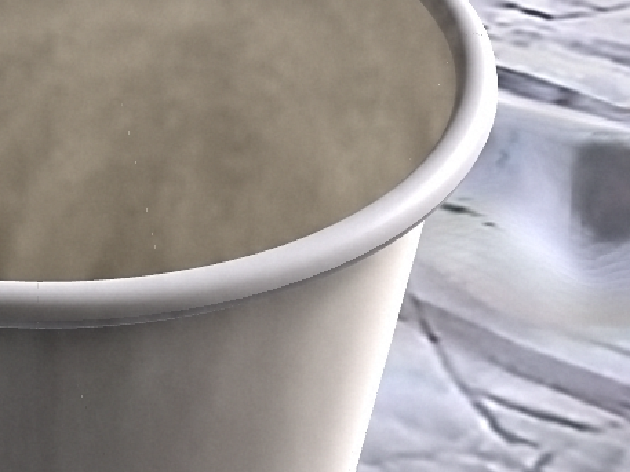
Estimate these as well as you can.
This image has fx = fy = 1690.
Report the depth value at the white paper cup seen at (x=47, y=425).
12.0 cm.
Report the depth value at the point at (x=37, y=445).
12.1 cm.
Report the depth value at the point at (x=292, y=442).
13.4 cm.
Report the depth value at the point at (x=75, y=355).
11.6 cm.
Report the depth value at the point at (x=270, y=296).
12.0 cm.
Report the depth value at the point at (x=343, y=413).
13.9 cm.
